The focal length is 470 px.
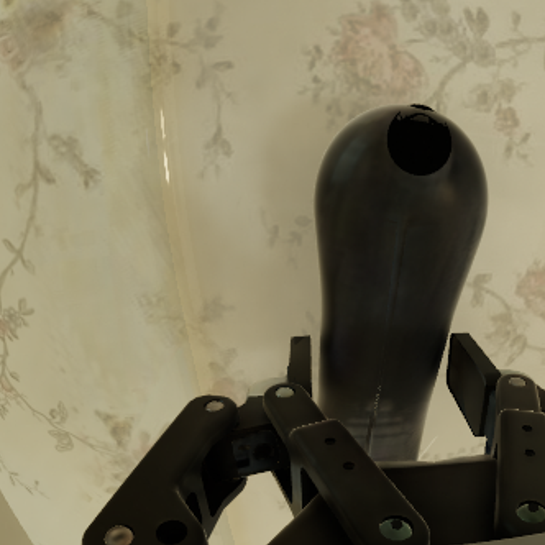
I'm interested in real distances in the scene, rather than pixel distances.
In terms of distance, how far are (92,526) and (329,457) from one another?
0.048m

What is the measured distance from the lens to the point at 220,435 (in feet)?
0.351

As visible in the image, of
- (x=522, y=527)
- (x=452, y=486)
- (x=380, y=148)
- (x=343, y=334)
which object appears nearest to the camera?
(x=522, y=527)

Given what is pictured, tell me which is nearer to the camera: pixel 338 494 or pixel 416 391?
pixel 338 494

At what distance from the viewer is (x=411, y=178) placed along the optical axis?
11.3 cm

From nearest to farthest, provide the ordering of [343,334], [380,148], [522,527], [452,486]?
[522,527]
[452,486]
[380,148]
[343,334]

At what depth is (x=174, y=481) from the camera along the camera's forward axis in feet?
0.286

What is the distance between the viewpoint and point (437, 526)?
7.2 centimetres

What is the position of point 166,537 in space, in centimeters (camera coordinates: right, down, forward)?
(-2.1, 4.8, 7.5)

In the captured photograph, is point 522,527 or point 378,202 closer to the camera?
point 522,527

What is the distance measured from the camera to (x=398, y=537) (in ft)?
0.207

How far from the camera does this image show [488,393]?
0.123 meters

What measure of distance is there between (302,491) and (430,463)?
0.029 metres

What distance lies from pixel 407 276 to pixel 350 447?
55 millimetres

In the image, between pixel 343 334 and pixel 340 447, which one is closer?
pixel 340 447

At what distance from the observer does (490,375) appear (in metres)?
0.125

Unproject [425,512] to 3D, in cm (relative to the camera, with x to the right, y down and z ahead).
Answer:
(2.8, 4.5, 7.6)

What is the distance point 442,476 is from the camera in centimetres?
8.5

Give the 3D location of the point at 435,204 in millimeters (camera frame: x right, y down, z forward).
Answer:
(41, -18, 114)

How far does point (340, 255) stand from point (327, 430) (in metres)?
0.053

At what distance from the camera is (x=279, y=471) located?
0.392 feet

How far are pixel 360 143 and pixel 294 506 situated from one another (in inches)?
3.66

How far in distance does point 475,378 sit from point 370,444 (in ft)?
0.157
